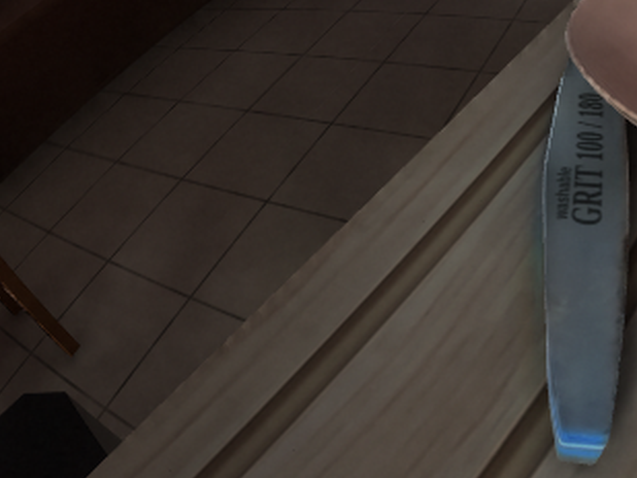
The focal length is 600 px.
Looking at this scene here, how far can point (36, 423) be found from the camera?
0.831m

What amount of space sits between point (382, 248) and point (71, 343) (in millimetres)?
1218

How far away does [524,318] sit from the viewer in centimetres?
15.2

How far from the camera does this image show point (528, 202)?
178 mm

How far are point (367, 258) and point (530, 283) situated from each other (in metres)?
0.050

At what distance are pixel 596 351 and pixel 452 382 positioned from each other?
3.7cm

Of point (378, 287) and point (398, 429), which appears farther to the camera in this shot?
point (378, 287)

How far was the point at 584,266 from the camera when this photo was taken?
142mm

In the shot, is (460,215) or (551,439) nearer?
(551,439)

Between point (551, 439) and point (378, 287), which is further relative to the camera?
point (378, 287)

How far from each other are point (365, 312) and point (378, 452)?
0.043 meters

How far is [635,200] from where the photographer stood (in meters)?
0.165

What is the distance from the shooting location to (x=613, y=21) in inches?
7.13

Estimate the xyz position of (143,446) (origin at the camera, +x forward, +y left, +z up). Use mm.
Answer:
(159, 50, -58)

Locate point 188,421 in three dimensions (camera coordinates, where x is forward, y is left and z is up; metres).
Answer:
(0.161, 0.037, -0.051)

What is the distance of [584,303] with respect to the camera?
5.33 inches

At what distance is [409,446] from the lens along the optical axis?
0.454ft
